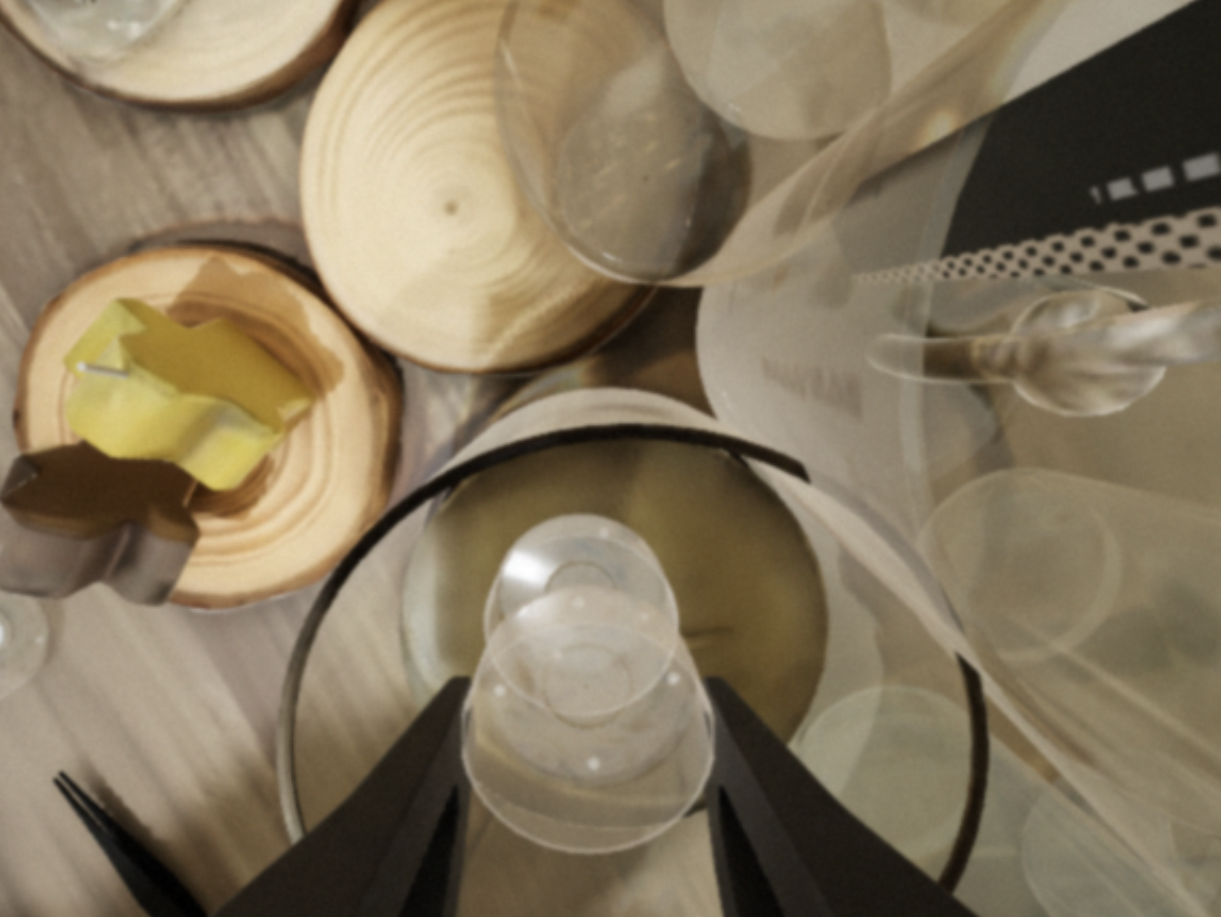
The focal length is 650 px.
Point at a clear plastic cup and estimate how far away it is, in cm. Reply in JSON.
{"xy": [562, 760], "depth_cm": 11.0}
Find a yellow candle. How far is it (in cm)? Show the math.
Position in the image: (139, 403)
Opposite edges: (91, 325), (257, 463)
Size in pixels = √((257 - 91)² + (463 - 325)²) = 216 px
Real size ≈ 4.2 cm
Distance = focal length × real size / size in pixels = 650 × 4.2 / 216 = 12.6 cm
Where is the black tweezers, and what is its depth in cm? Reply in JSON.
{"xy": [120, 849], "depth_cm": 18.7}
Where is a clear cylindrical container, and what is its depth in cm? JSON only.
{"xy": [577, 94], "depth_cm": 14.9}
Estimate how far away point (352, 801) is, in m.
0.07
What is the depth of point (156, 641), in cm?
18.6
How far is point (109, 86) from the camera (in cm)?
15.4
